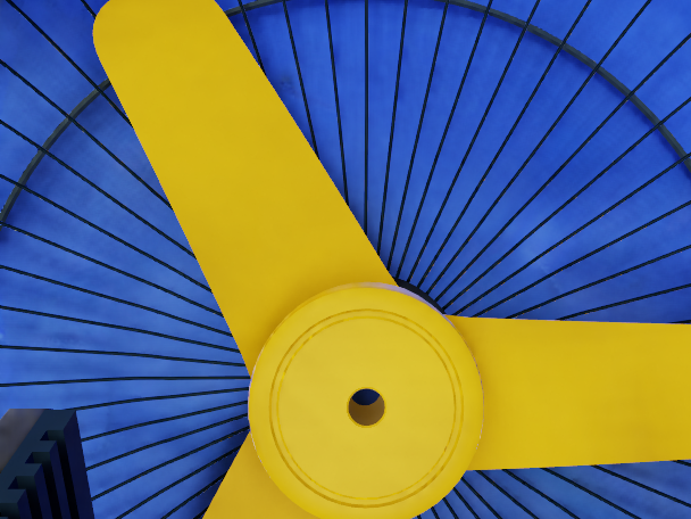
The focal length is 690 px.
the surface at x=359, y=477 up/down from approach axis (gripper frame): Down 3.9 centimetres.
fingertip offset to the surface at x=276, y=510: Left 2.5 centimetres, down 5.6 centimetres, forward 5.3 centimetres.
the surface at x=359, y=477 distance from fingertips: 5.9 centimetres.
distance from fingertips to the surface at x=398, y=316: 6.0 centimetres.
